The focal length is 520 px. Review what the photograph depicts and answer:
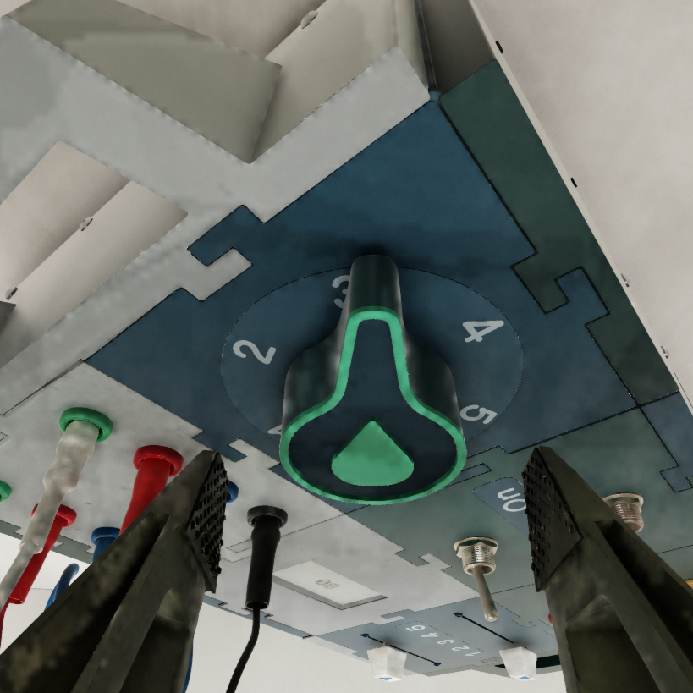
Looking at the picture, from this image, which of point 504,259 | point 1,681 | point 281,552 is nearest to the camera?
point 1,681

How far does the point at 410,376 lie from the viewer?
0.104 m

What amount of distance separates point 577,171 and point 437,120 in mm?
122

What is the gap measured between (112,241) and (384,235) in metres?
0.075

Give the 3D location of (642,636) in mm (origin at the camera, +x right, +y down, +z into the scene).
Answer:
(45, 44, 79)

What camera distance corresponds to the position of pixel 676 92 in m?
0.161

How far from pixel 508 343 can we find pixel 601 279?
0.079 feet

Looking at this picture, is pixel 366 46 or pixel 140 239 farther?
pixel 140 239

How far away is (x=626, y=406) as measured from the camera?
136 mm

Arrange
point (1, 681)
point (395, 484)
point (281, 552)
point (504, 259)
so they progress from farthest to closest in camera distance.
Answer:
1. point (281, 552)
2. point (395, 484)
3. point (504, 259)
4. point (1, 681)

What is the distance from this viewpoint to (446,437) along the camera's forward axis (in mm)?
113

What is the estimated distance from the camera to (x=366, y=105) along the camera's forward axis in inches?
3.23

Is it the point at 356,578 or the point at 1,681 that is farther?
the point at 356,578

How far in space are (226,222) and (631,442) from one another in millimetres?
126

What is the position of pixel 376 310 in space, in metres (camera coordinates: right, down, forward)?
(0.005, -0.006, 0.086)

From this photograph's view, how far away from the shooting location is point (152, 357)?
127 mm

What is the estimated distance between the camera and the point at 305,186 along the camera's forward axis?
9.3cm

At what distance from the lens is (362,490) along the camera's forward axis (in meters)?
0.130

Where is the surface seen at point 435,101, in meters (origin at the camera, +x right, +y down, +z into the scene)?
(0.014, -0.039, 0.081)

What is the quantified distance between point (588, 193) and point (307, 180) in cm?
13.8

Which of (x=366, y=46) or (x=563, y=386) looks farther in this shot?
(x=563, y=386)

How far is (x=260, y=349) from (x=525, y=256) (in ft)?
0.204

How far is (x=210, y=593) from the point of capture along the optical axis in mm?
242
